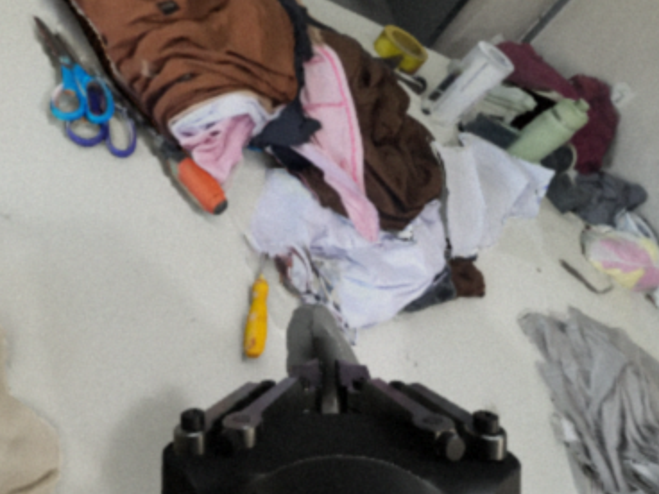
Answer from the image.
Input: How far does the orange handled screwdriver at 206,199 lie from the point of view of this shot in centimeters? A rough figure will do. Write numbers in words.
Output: Forty-seven centimetres.
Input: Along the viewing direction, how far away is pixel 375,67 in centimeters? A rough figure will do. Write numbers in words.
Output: Sixty-five centimetres.
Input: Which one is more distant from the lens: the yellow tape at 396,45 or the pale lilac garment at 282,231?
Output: The yellow tape.
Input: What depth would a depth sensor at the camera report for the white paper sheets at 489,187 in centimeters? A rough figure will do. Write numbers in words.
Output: Eighty-six centimetres.
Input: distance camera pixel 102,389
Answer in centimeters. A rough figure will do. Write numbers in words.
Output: Thirty-five centimetres.
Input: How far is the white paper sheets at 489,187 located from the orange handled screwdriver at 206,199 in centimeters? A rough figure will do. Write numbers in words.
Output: Fifty-nine centimetres.
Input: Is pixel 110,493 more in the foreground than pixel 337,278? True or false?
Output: True.
